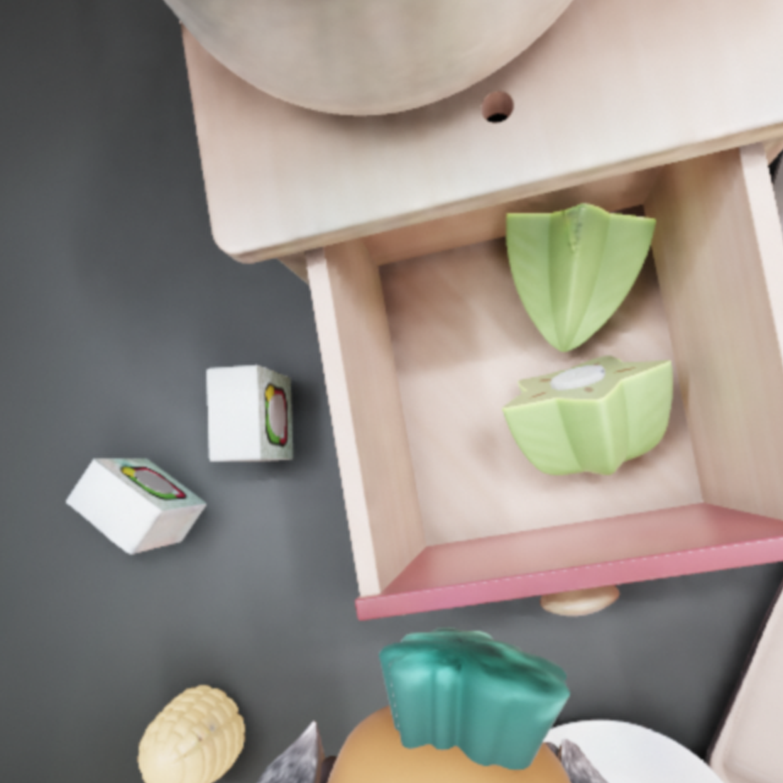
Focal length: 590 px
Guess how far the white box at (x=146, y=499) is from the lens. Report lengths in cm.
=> 23.0 cm
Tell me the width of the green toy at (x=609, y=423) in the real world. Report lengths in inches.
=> 2.1 in
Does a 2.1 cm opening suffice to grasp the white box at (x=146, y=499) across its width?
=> no
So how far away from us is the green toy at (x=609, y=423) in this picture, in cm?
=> 17.4 cm
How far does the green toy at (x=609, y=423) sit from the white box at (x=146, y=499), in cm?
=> 17.4 cm
